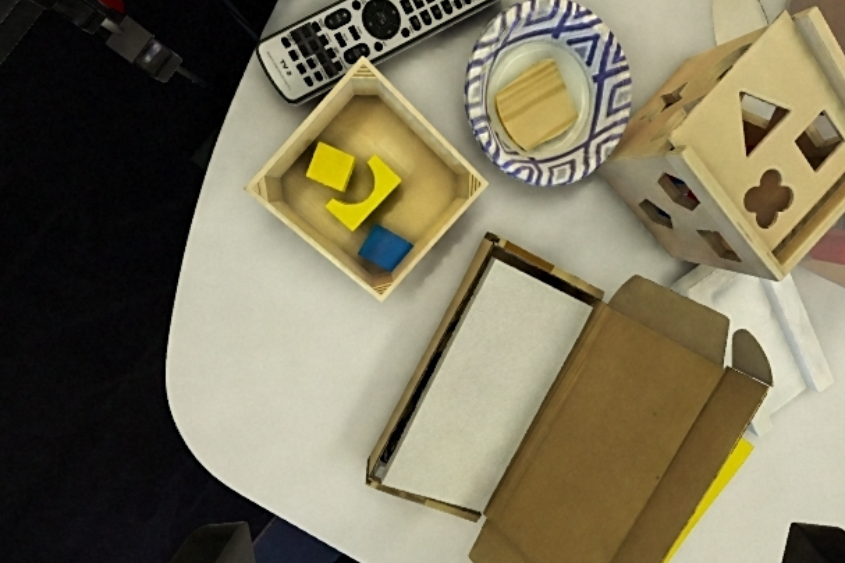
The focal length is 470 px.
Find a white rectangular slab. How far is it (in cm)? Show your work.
Position in the image: (467, 379)
Edge pixels: (433, 498), (542, 281)
Size in the image = sqrt((542 - 433)**2 + (498 - 281)**2) = 243 px
True size ~ 22.9 cm
Distance = focal length * true size / size in the image = 470 * 22.9 / 243 = 44.3 cm
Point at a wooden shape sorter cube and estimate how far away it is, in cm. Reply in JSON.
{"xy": [796, 194], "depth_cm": 36.8}
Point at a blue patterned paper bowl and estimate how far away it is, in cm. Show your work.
Position in the image: (568, 25)
Edge pixels: (463, 91), (632, 91)
Size in the image = 632 - 463 = 169 px
True size ~ 15.1 cm
Distance = focal length * true size / size in the image = 470 * 15.1 / 169 = 42.0 cm
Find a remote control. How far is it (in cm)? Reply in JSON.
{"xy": [444, 3], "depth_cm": 37.9}
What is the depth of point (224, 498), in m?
1.21
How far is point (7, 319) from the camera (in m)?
1.02
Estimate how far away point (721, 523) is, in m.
0.60
